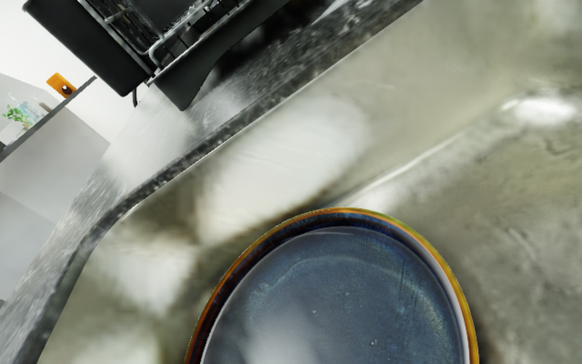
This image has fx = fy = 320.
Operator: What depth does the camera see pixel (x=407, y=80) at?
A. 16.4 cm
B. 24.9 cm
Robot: B
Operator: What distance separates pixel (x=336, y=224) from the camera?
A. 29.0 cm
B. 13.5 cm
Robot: A
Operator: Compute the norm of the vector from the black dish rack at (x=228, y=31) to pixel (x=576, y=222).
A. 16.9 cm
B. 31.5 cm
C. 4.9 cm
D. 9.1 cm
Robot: B
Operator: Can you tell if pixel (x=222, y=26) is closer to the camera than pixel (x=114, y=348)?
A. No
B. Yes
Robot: A
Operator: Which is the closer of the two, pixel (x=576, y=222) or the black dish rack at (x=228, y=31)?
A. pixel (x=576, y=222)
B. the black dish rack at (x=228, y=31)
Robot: A
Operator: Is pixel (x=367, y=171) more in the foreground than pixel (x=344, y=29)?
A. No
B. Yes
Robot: A
